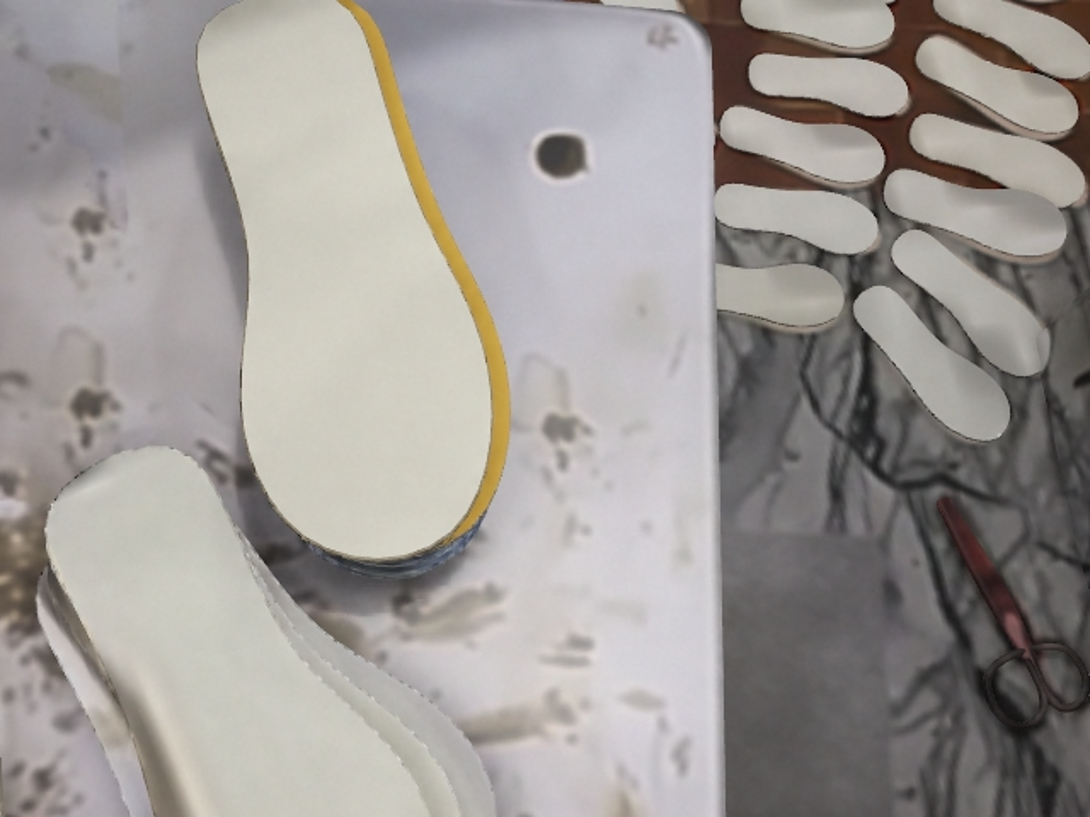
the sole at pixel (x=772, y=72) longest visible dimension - 0.2 meters
